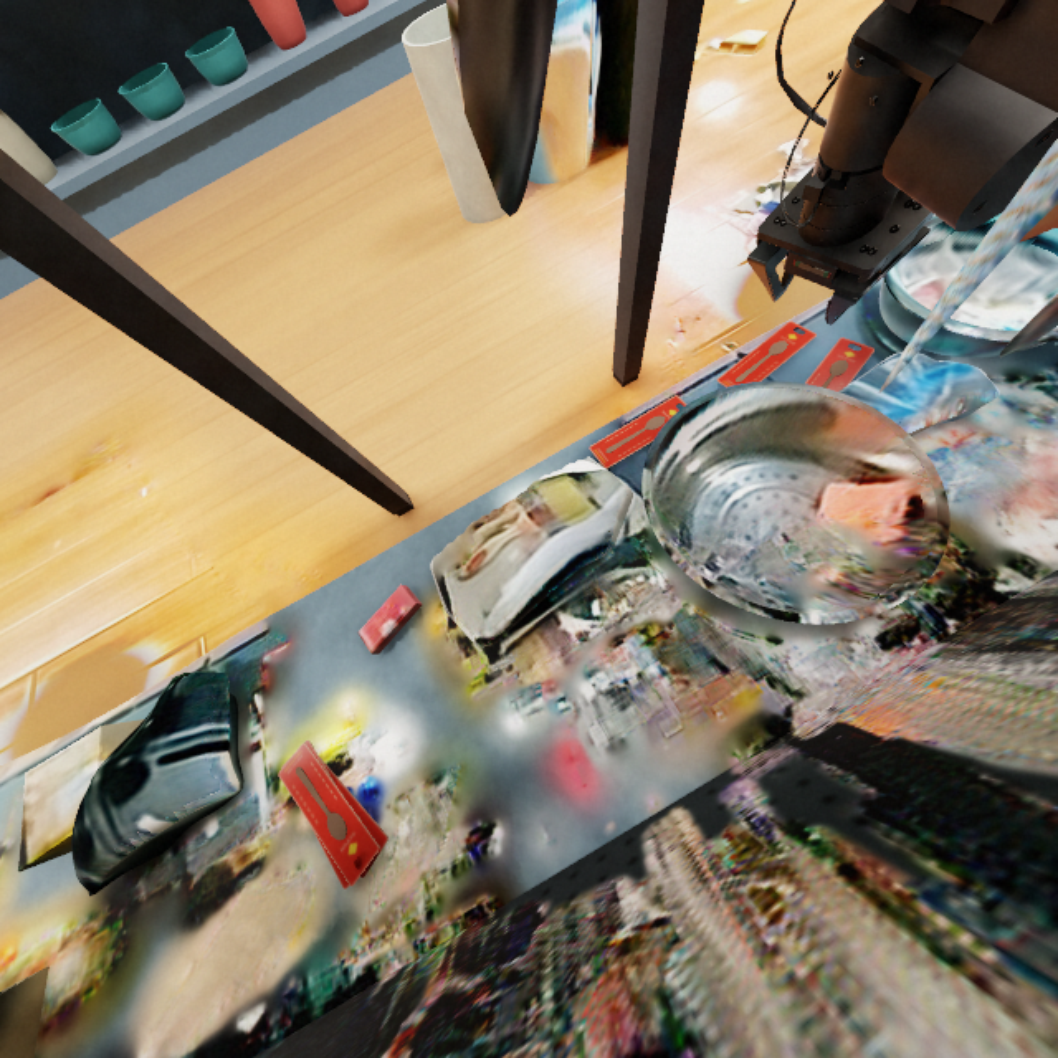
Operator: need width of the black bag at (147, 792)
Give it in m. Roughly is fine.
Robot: Best guess: 0.12 m.
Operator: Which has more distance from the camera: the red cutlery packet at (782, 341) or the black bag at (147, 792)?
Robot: Farther: the red cutlery packet
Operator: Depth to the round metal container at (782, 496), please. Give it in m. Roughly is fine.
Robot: Approximately 0.40 m.
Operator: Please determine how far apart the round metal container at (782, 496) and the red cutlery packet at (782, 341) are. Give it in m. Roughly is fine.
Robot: Approximately 0.25 m.
